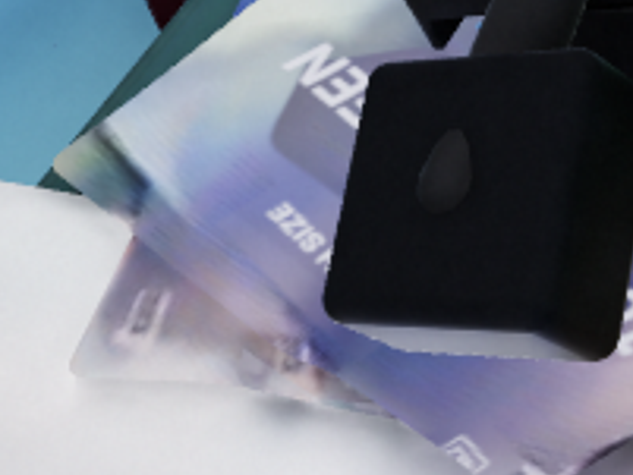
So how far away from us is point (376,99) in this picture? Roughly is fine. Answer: 27 centimeters.
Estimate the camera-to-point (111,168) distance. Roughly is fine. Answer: 60 centimeters.
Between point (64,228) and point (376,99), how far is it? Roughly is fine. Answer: 35 centimeters.
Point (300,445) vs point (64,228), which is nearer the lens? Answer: Point (300,445).
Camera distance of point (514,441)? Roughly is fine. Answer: 47 centimeters.
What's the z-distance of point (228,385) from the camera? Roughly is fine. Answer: 54 centimeters.
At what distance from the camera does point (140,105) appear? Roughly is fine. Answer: 62 centimeters.
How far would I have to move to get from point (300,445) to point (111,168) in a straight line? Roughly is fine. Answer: 14 centimeters.
